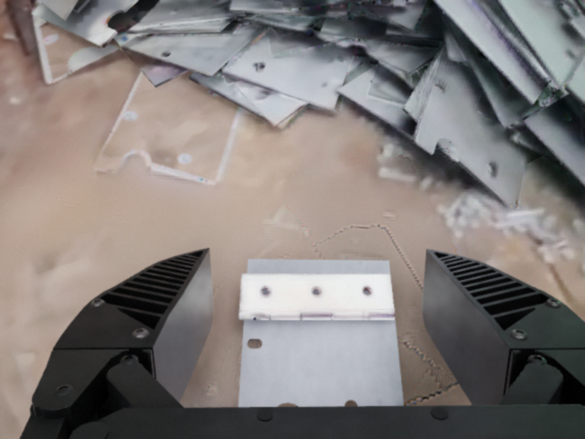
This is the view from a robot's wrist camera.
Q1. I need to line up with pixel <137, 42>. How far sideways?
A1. Maybe 3.6 inches to the left.

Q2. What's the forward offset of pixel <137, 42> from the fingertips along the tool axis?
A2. 4.7 inches forward.

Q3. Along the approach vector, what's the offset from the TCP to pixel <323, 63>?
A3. 4.0 inches or so.

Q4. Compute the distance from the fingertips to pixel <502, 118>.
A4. Estimated at 4.2 inches.

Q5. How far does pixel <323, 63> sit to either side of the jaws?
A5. Probably 0.3 inches to the right.

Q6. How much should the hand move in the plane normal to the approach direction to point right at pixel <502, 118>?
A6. You'd move 3.2 inches to the right and 2.0 inches up.

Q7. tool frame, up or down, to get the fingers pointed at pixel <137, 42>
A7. It's up.

